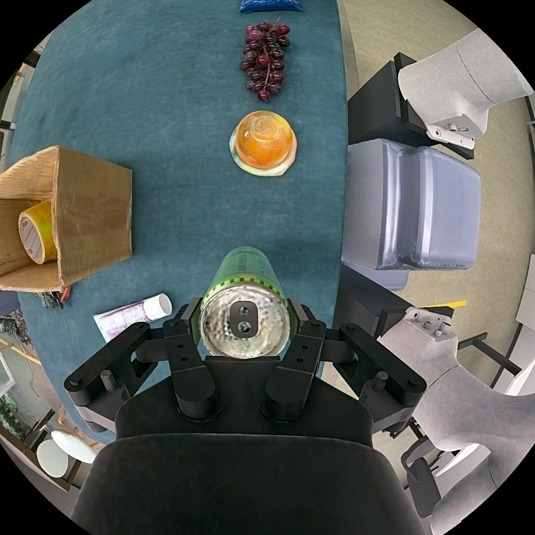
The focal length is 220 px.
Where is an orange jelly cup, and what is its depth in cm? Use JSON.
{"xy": [266, 137], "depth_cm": 21.7}
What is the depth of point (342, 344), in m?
0.103
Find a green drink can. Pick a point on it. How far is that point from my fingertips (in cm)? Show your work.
Where the fingertips would meet: at (245, 312), depth: about 15.1 cm
Green drink can: at (227, 326), depth: about 12.6 cm
Ahead = object depth - fingertip depth = 12.6 - 15.1 = -2.5 cm
Right of the fingertips: about -0.8 cm
Down from the fingertips: about 0.4 cm
Straight-line distance = sqrt(ahead^2 + right^2 + down^2) = sqrt((-2.5)^2 + (-0.8)^2 + 0.4^2) = 2.7 cm
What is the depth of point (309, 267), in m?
0.319
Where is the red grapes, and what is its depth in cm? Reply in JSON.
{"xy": [259, 69], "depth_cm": 22.7}
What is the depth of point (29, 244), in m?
0.213
